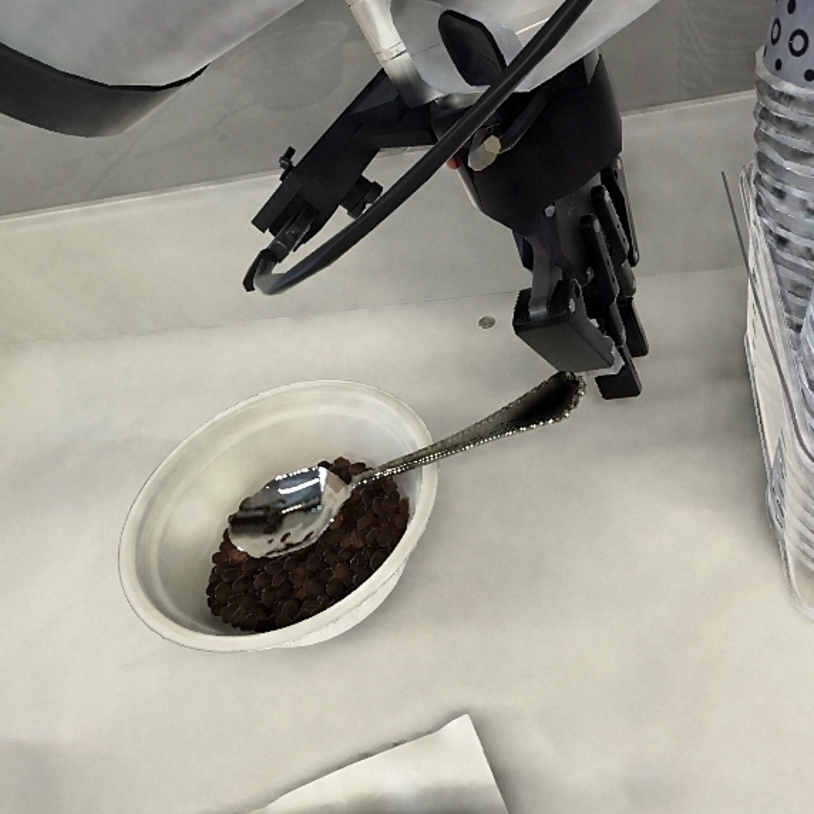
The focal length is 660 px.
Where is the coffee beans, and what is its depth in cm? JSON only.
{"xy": [228, 575], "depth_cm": 32.4}
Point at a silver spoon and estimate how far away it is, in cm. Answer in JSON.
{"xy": [562, 392], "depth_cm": 27.3}
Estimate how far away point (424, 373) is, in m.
0.438
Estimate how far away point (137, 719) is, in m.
0.317
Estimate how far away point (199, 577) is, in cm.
34.0
